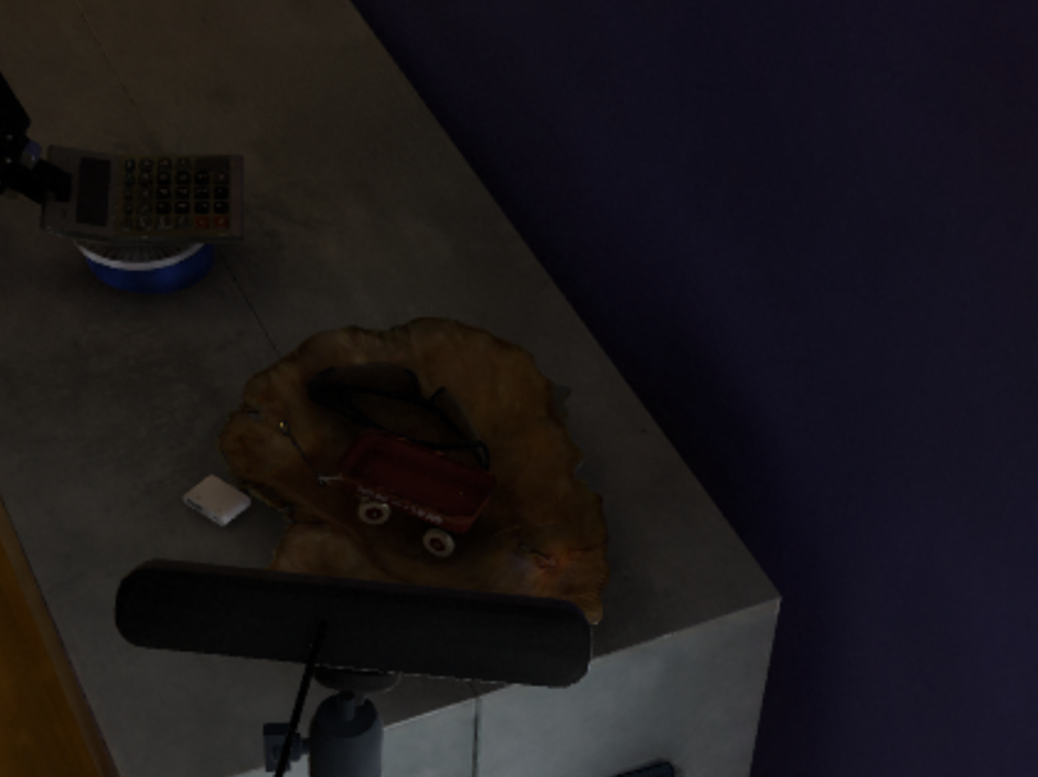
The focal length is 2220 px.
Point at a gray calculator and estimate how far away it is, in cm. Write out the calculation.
Position in the image: (124, 202)
Edge pixels: (41, 193), (243, 204)
Apparent size = sqrt((243 - 41)^2 + (204 - 193)^2) = 202 px
Actual size ≈ 14.5 cm
Depth = focal length * actual size / apparent size = 2220 * 14.5 / 202 = 159.4 cm
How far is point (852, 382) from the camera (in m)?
1.390
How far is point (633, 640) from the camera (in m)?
1.441
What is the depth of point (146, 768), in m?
1.340
